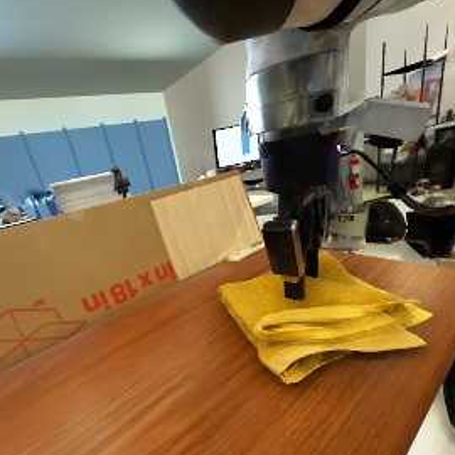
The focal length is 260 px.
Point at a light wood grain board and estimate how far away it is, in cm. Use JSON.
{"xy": [196, 214], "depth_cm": 49.5}
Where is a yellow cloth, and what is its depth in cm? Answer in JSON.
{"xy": [290, 341], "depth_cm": 24.9}
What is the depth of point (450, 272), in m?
0.33
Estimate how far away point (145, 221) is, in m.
0.44
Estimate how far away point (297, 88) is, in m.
0.21
